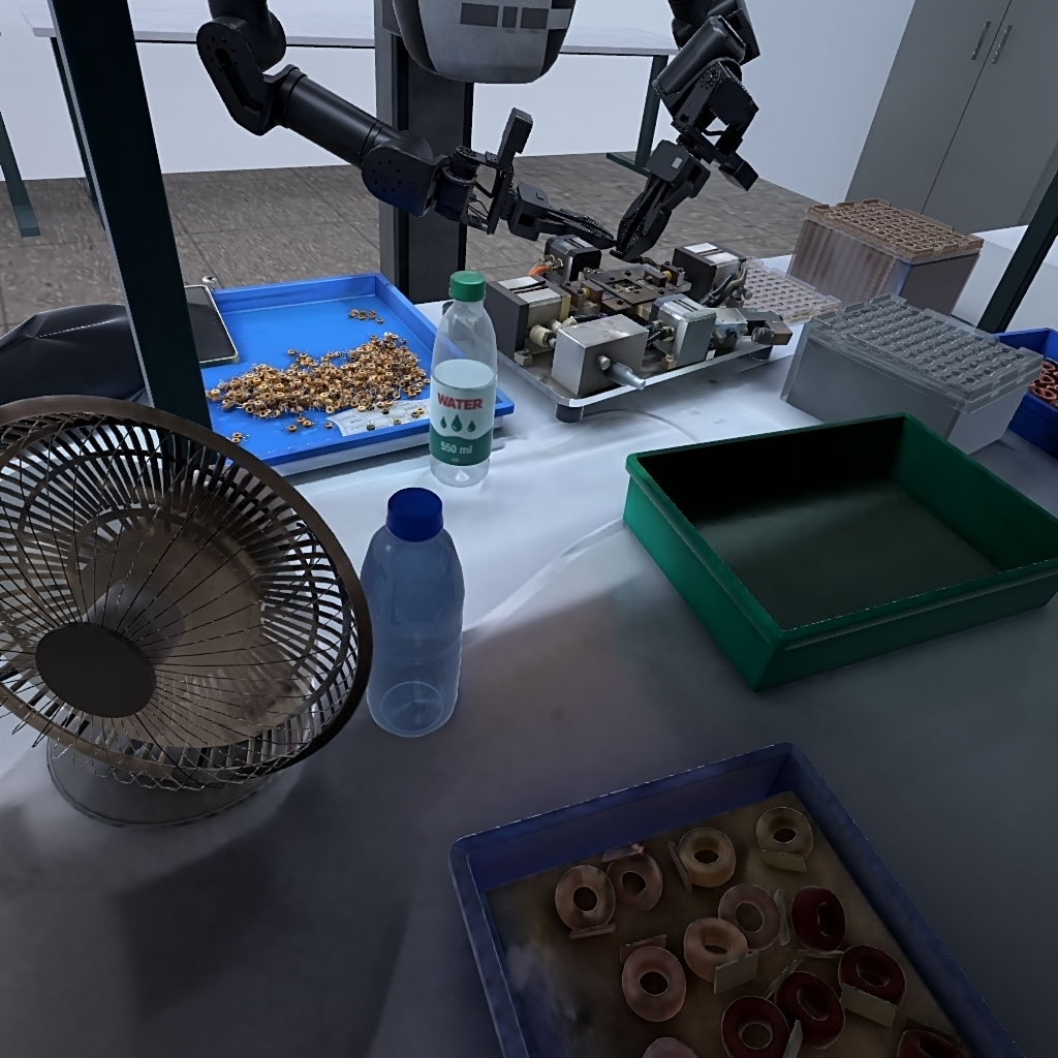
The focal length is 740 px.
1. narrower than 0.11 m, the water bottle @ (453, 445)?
yes
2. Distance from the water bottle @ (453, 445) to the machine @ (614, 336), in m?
0.262 m
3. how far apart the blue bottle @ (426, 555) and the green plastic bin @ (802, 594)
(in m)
0.422 m
